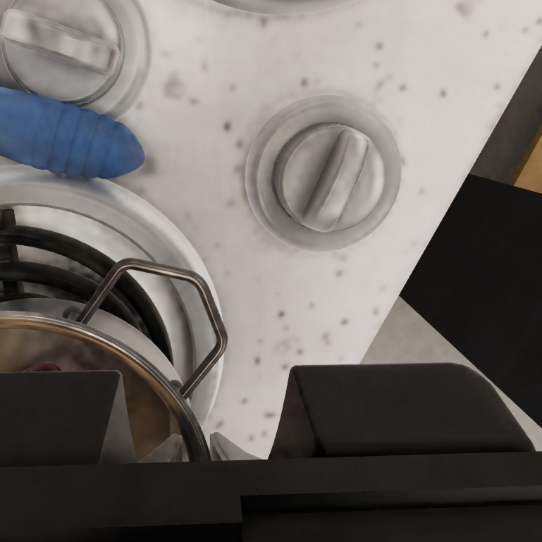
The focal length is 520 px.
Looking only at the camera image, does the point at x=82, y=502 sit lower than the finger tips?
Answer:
yes
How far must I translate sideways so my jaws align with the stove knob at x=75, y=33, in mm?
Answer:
31 mm left
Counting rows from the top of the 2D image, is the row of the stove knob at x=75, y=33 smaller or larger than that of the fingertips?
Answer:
smaller
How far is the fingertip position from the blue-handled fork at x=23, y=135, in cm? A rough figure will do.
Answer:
~10 cm
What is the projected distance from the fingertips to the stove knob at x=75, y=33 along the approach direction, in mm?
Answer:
~49 mm
